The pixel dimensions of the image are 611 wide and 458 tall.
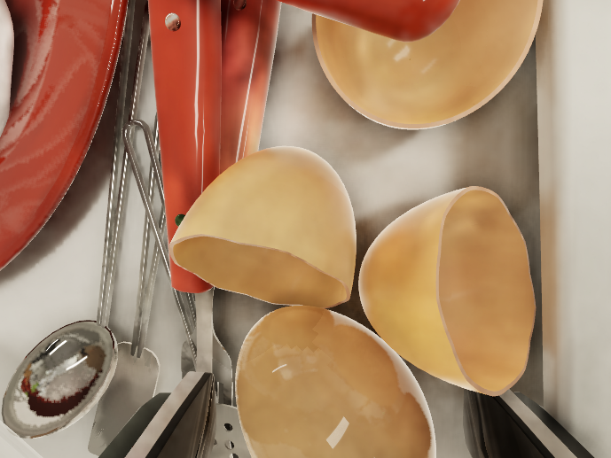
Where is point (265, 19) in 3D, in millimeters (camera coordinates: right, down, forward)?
(-11, -58, 93)

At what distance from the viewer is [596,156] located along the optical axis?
63 mm

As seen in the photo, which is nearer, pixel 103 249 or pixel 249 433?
pixel 249 433

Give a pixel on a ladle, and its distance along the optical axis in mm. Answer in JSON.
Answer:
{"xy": [52, 388], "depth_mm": 126}

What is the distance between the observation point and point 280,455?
7.2cm

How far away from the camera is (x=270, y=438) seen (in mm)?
74

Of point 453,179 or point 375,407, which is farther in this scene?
point 453,179

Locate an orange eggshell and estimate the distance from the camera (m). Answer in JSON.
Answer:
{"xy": [483, 295], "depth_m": 0.092}

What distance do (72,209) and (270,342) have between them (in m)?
0.098

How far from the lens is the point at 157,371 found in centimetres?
12.7

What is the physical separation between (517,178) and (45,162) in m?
0.137

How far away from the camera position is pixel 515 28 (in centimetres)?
6.9

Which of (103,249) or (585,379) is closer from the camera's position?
(585,379)

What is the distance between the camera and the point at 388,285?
0.070m

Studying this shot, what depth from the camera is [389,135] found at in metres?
0.100

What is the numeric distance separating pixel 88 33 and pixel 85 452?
0.515 feet

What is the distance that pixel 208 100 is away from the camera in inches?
3.51

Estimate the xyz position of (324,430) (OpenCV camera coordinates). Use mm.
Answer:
(4, 42, 70)

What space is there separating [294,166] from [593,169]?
6.0 cm
